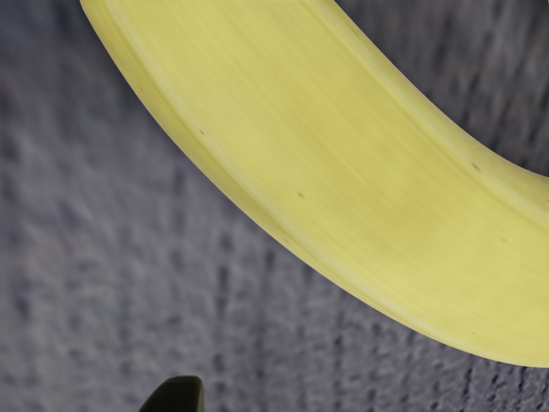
Relative to the camera, the spot at (x=157, y=187) sits at a depth of 14.5 cm.
The 3D distance between the spot at (x=157, y=187) and the spot at (x=411, y=373) comes to 10.5 cm.
Between the spot at (x=228, y=98) and the spot at (x=452, y=116), the distance is 7.4 cm.
Of the spot at (x=228, y=98) and the spot at (x=411, y=373), the one farther from the camera is the spot at (x=411, y=373).
From where the picture was taken, the spot at (x=299, y=299) is about 17.8 cm away.
The spot at (x=270, y=232) appears at a camera distance of 12.5 cm.
Going straight from the spot at (x=270, y=232) to the spot at (x=299, y=299) covers 5.6 cm.
